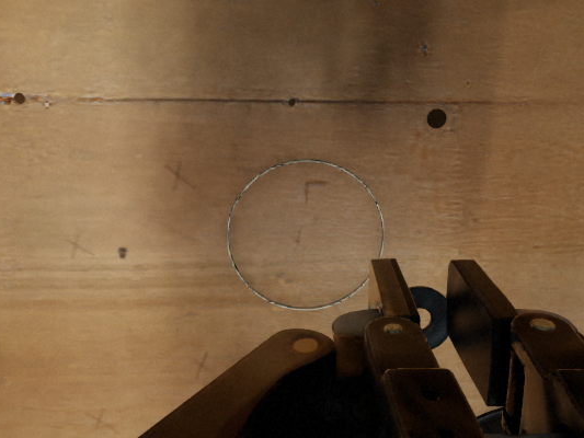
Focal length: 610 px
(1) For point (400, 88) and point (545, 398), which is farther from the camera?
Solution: Point (400, 88).
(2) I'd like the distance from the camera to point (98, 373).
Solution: 32.7 cm.
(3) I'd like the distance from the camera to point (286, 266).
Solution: 31.2 cm.
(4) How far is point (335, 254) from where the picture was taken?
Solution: 31.0 cm.
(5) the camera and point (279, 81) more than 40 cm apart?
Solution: No.
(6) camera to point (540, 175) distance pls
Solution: 30.0 cm.
